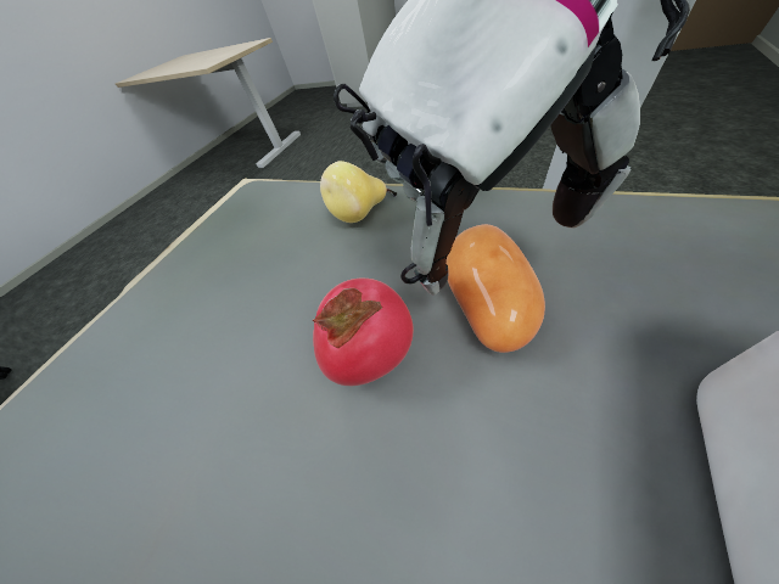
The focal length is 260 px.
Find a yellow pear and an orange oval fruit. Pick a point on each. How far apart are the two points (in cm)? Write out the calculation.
Yellow pear: pixel (348, 189), depth ≈ 29.2 cm
Orange oval fruit: pixel (488, 269), depth ≈ 19.4 cm
Difference across the image ≈ 15.8 cm
Depth difference = 29.2 - 19.4 = 9.8 cm
Total distance = √(difference across the image² + depth difference²) = √(15.8² + 9.8²) = 18.6 cm
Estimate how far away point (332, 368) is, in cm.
16.7
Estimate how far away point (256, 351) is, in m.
0.25
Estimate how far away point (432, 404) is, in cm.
19.4
